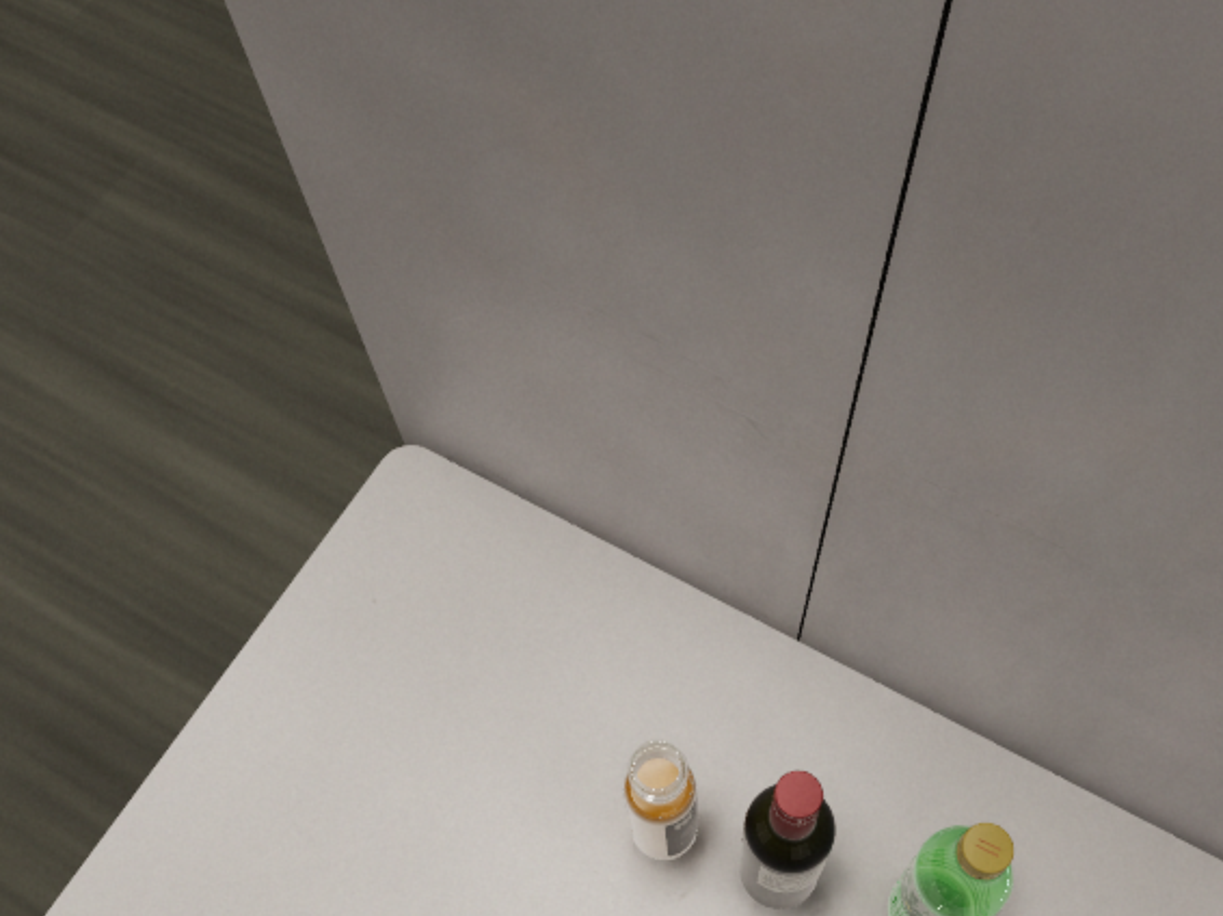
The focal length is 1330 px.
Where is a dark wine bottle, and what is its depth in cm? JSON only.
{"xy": [774, 826], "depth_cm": 84.1}
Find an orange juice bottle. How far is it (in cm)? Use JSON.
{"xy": [664, 826], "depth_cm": 91.0}
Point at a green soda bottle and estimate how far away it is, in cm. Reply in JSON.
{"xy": [936, 886], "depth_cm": 82.1}
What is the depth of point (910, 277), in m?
0.617
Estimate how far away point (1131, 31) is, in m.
0.445
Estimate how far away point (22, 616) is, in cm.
195.0
